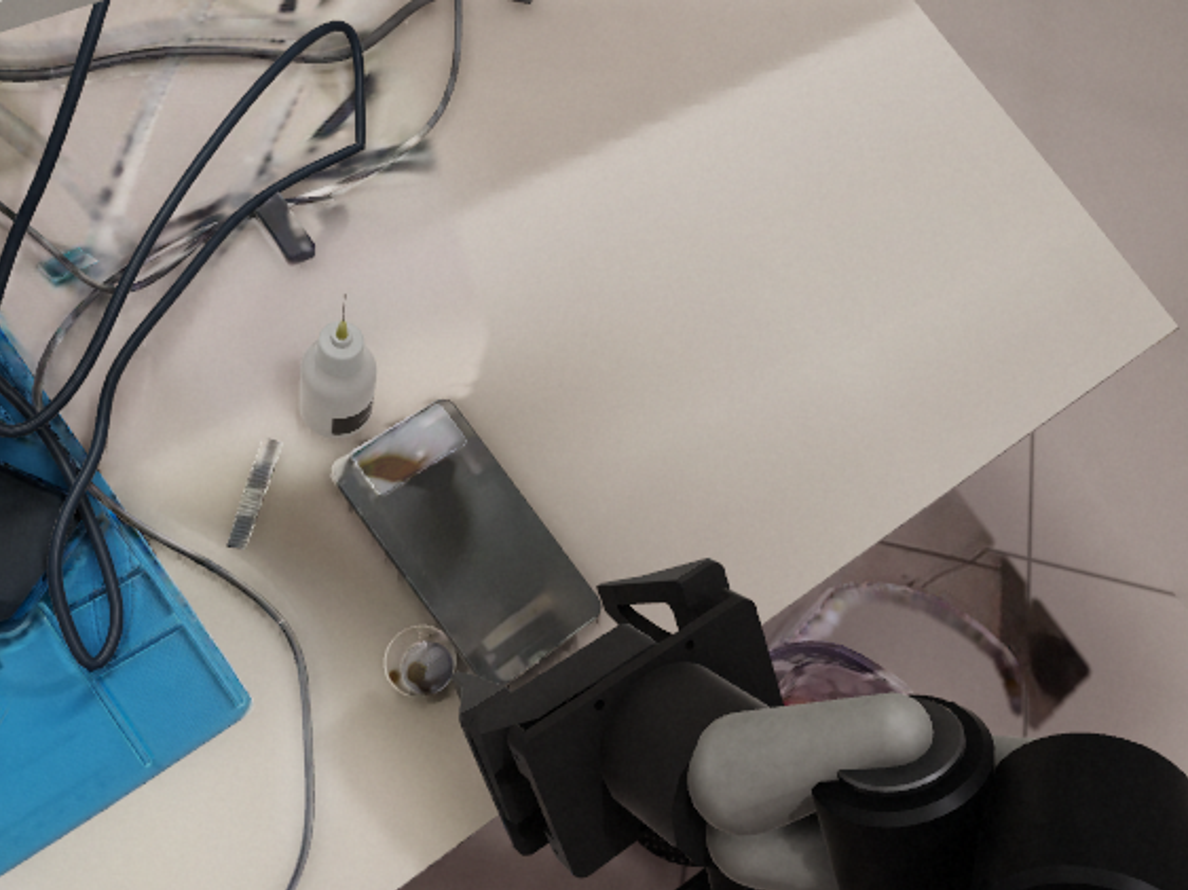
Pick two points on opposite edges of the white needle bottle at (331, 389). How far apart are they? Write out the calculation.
Real span ~ 3.4 cm
Endpoints: (300, 386), (373, 395)
Span in the image = sqrt((373 - 300)**2 + (395 - 386)**2) = 74 px
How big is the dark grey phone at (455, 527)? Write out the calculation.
Real span ~ 14.2 cm
Endpoints: (385, 431), (549, 654)
Span in the image = sqrt((549 - 385)**2 + (654 - 431)**2) = 277 px
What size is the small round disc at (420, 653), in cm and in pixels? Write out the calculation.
Real span ~ 3.6 cm
Endpoints: (420, 625), (420, 697)
Span in the image = 697 - 625 = 72 px
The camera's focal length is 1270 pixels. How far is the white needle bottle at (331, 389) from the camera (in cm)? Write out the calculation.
Depth = focal length * real span / span in the image = 1270 * 3.4 / 74 = 58.4 cm
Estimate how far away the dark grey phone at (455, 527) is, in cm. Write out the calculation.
Depth = focal length * real span / span in the image = 1270 * 14.2 / 277 = 65.1 cm
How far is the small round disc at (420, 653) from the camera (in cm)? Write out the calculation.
Depth = focal length * real span / span in the image = 1270 * 3.6 / 72 = 63.5 cm
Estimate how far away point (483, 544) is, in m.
0.647
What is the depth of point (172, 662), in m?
0.588
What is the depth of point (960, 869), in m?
0.375
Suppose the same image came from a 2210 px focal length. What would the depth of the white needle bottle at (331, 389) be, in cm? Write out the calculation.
Depth = focal length * real span / span in the image = 2210 * 3.4 / 74 = 101.5 cm
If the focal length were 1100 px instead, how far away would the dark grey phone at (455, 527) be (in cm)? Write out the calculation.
Depth = focal length * real span / span in the image = 1100 * 14.2 / 277 = 56.4 cm
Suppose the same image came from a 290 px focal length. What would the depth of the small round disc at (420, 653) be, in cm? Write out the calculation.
Depth = focal length * real span / span in the image = 290 * 3.6 / 72 = 14.5 cm
